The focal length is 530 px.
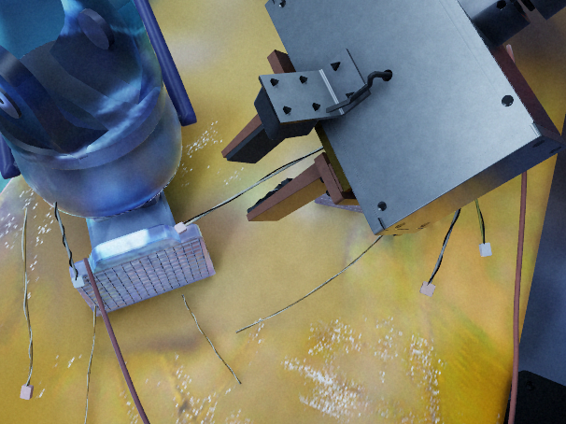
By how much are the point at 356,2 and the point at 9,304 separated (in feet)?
1.086

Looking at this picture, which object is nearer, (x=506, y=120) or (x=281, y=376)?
(x=506, y=120)

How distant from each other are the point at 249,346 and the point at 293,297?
1.97 inches

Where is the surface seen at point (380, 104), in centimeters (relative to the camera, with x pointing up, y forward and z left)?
(5.0, 24.1, -4.5)

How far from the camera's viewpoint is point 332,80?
0.255 m

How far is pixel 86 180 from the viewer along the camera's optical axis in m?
0.329

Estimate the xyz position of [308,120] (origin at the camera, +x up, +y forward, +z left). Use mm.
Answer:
(43, 243, -12)

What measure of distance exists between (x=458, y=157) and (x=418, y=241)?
22.7cm

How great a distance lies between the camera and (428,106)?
0.226 meters

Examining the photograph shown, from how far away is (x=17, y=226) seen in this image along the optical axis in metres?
0.426

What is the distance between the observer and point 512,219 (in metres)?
0.448

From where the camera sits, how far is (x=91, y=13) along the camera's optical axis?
0.309 metres

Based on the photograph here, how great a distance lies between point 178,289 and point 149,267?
0.050m

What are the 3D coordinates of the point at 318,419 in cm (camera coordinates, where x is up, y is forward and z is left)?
(-14.7, 37.4, -2.5)

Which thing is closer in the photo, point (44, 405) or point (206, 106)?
point (44, 405)

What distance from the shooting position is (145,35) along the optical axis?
313 millimetres

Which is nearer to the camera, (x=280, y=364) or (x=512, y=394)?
(x=512, y=394)

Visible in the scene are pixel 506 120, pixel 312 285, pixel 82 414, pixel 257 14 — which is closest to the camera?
pixel 506 120

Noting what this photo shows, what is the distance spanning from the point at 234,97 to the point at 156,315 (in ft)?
0.695

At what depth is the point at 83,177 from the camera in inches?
12.89

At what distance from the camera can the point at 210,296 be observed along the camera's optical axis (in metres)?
0.408

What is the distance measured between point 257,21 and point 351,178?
338mm

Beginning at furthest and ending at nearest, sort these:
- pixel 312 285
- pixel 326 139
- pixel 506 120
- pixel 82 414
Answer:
pixel 312 285 > pixel 82 414 > pixel 326 139 > pixel 506 120
